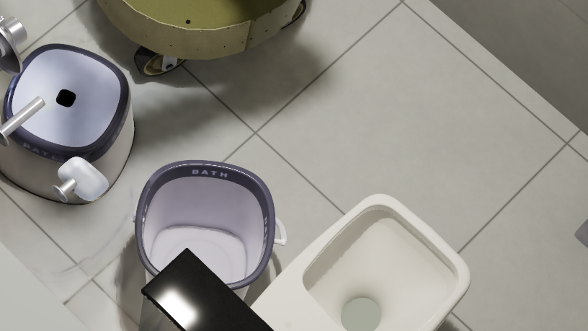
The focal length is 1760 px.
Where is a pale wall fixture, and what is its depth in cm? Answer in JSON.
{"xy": [73, 176], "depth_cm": 394.7}
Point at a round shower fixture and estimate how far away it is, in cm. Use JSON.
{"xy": [1, 48], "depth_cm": 357.3}
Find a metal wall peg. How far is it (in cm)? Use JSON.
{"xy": [35, 104], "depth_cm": 397.8}
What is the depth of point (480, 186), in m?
4.72
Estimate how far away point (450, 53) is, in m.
4.92
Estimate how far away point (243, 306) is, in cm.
389.4
